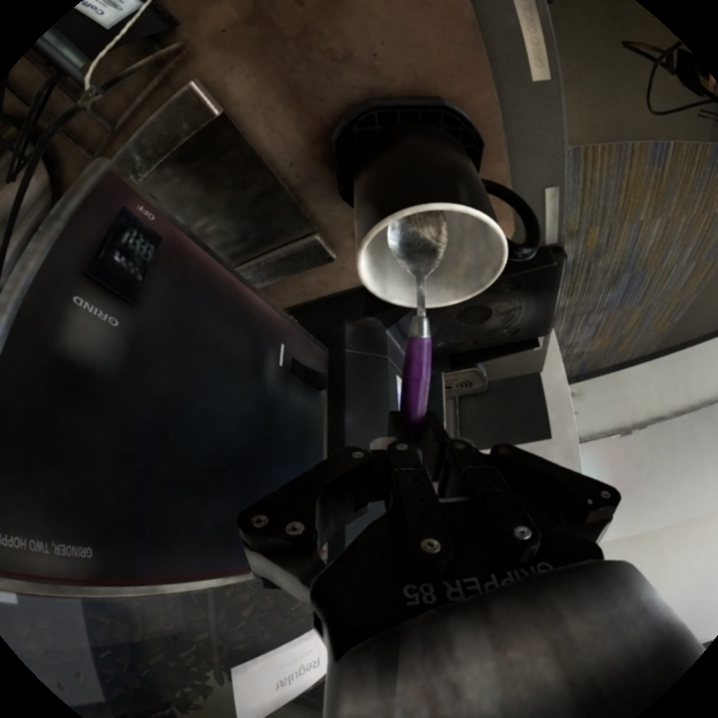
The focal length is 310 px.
Not the pixel distance, the real one: how far is the black rack near x=138, y=101 from the mug near x=421, y=181? [centimeters] 20.6 centimeters.
Not the pixel distance, the real one: how far is the spoon near x=418, y=249 from the black drip tray near x=464, y=125? [centimeters] 9.9 centimeters.
Not the pixel distance, the real one: how far is the spot at pixel x=536, y=232 from the spot at pixel x=214, y=36? [centimeters] 24.2 centimeters.
